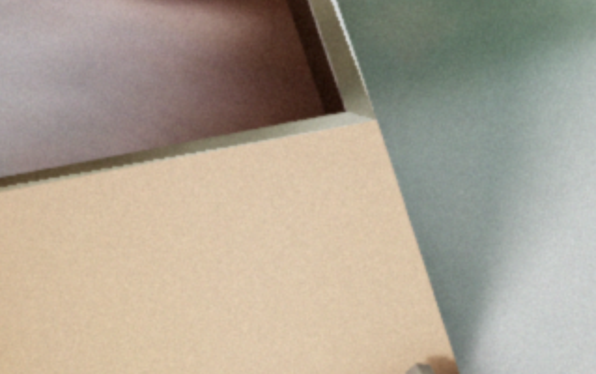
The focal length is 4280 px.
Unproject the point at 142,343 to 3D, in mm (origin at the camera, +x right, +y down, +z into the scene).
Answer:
(-18, 18, 501)

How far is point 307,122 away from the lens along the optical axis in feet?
1.59

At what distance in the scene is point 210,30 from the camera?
55.9 centimetres

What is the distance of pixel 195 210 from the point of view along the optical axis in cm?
49.0

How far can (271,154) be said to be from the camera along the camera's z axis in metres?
0.49

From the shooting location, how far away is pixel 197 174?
48.7 cm

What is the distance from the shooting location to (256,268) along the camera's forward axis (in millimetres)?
496

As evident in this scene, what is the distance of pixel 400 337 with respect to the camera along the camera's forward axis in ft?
1.65

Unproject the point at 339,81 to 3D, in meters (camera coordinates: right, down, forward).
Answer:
(0.005, -0.012, 0.491)

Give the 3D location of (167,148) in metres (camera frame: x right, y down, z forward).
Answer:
(-0.015, -0.004, 0.487)

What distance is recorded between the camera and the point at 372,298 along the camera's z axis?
1.638 ft

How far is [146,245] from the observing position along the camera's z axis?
1.616 ft

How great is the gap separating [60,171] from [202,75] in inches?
2.57

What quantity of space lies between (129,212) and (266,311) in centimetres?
2.2

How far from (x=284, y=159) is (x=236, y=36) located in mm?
73

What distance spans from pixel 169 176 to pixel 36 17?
0.275 feet
